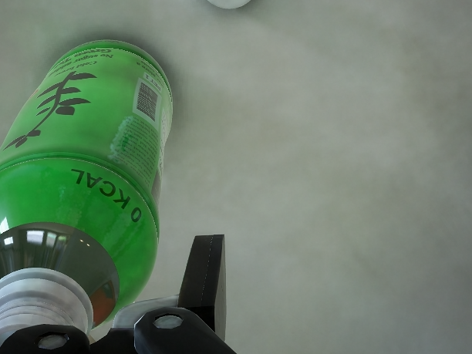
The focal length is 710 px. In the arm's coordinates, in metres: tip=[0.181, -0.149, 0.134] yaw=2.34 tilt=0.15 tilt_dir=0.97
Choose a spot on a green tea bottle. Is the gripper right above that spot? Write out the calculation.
Green tea bottle: at (20, 245)
Spot straight below the gripper: (271, 26)
Error right in the image ≈ -0.091 m
Error up in the image ≈ -0.019 m
Image right, in the arm's axes = (cos(yaw), sin(yaw)) = (cos(2.34), sin(2.34)) = (-0.696, 0.718)
Image up, in the arm's axes = (-sin(yaw), cos(yaw)) = (-0.718, -0.696)
Move = error right × image right + error up × image up = -0.091 × (-0.696, 0.718) + (-0.019) × (-0.718, -0.696) = (0.077, -0.052) m
Goal = tip + move = (0.181, -0.149) + (0.077, -0.052) = (0.258, -0.201) m
Distance to move = √(0.077² + (-0.052)²) = 0.093 m
Lined up (within 0.02 m)? 0.093 ≥ 0.02, so no
